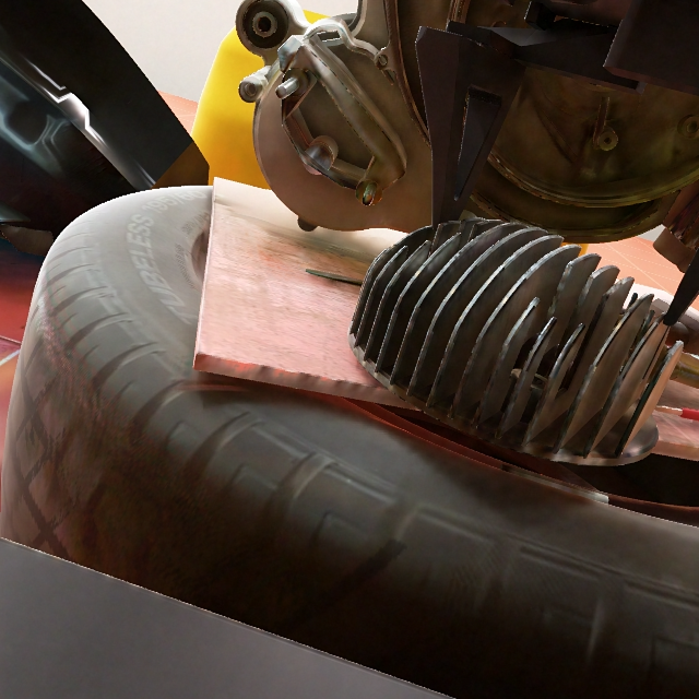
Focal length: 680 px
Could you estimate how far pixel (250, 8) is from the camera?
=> About 17.1 inches.
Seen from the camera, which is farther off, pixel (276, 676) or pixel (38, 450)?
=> Pixel (38, 450).
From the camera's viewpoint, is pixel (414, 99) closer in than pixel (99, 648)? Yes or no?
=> No.
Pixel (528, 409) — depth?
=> About 9.4 inches.
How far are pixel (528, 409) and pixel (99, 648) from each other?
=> About 6.8 inches.
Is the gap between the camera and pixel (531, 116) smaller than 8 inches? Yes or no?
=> No.
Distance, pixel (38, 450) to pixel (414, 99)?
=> About 10.3 inches.
